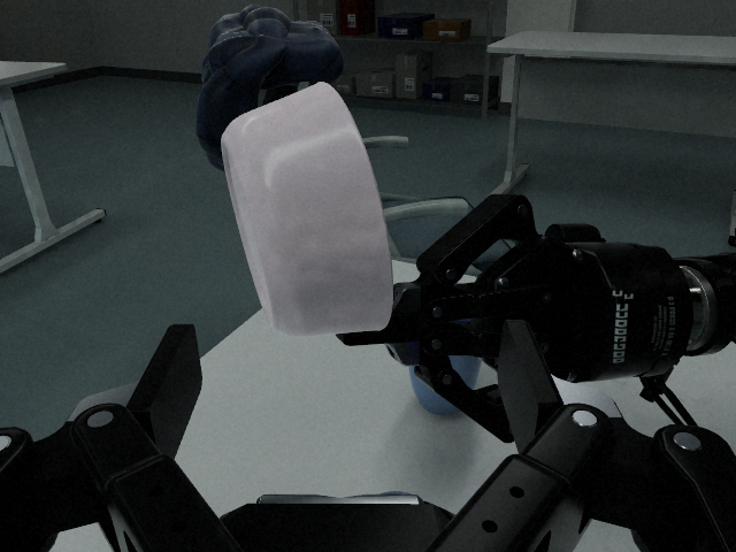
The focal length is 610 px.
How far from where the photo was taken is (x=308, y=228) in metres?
0.228

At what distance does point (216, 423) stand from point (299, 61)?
2.668ft

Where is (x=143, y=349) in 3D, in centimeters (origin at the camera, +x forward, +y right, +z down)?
(201.1, -74.0, 24.0)

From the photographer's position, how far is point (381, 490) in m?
0.492

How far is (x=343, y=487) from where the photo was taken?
0.496 m

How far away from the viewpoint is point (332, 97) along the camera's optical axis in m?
0.244

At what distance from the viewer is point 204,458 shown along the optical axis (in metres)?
0.529

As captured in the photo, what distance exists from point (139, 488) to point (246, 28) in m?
1.282

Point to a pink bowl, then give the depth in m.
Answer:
(313, 213), 0.227 m

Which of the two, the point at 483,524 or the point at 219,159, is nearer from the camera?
the point at 483,524

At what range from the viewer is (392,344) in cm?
29.1

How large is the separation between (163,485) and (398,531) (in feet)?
0.132

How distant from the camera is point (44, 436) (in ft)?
5.429

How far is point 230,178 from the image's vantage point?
0.973ft

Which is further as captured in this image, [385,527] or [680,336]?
[680,336]

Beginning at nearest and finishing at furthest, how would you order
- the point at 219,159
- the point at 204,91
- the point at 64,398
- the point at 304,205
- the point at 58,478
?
1. the point at 58,478
2. the point at 304,205
3. the point at 204,91
4. the point at 219,159
5. the point at 64,398

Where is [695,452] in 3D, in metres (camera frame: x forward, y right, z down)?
(0.116, 0.062, 0.033)

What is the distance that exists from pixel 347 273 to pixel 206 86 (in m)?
1.018
